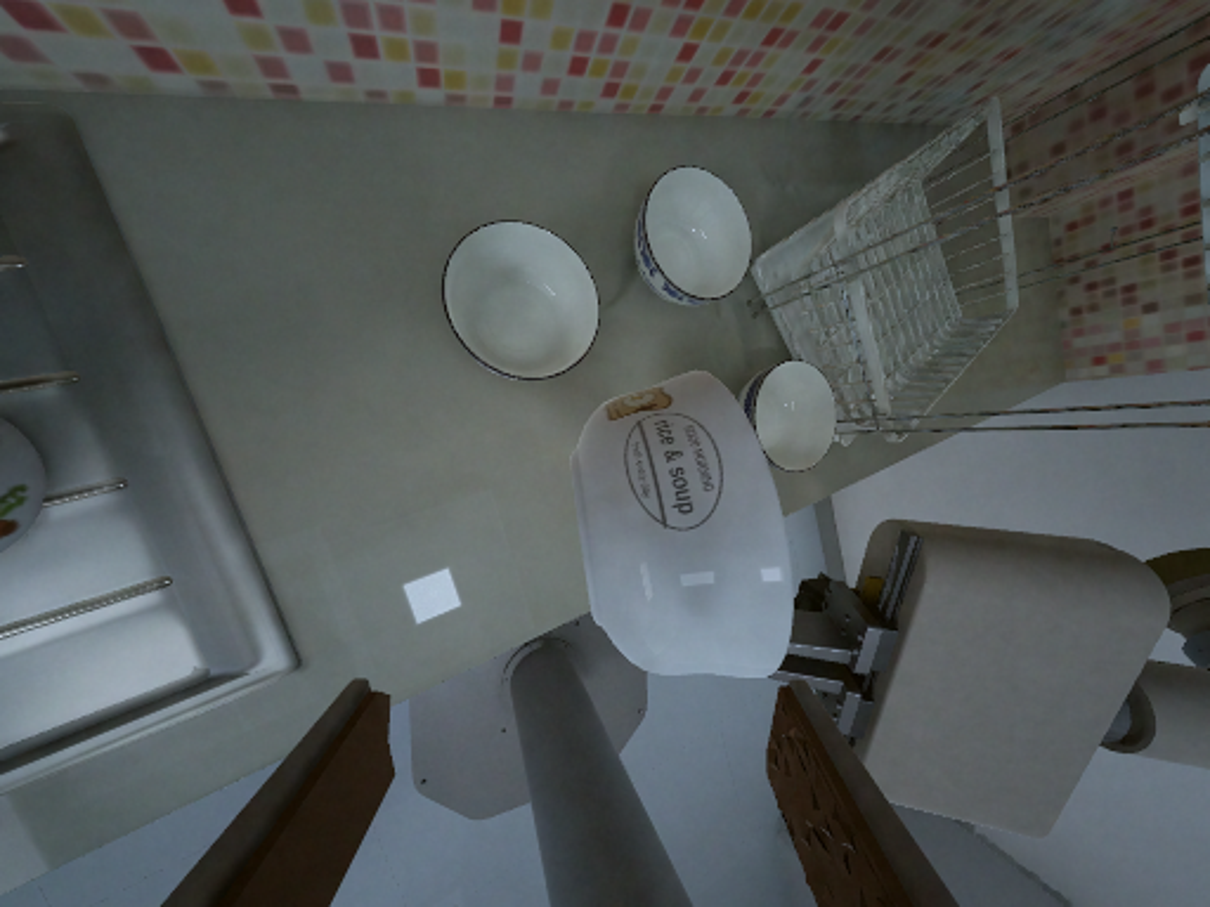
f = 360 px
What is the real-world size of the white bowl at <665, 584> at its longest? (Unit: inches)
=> 4.4 inches
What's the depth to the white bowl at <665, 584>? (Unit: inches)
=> 4.6 inches
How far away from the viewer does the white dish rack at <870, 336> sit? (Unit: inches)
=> 17.2 inches
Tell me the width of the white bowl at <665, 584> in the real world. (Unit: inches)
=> 2.8 inches
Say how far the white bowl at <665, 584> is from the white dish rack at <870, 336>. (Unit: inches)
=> 18.8 inches
